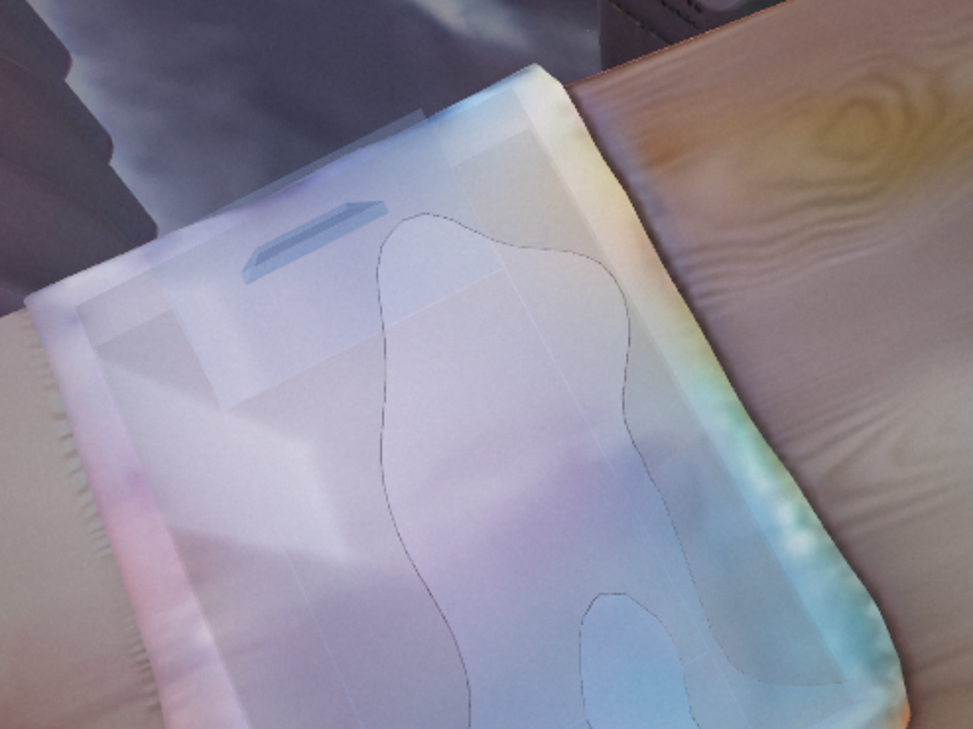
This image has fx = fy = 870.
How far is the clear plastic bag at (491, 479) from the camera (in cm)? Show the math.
True size ≈ 28.4 cm
Edges: (208, 632), (677, 379)
Size in the image = √((677 - 208)² + (632 - 379)²) = 533 px
Distance = focal length · true size / size in the image = 870 · 28.4 / 533 = 46.4 cm
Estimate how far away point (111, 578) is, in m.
0.48
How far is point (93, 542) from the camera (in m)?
0.49
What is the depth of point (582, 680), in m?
0.44
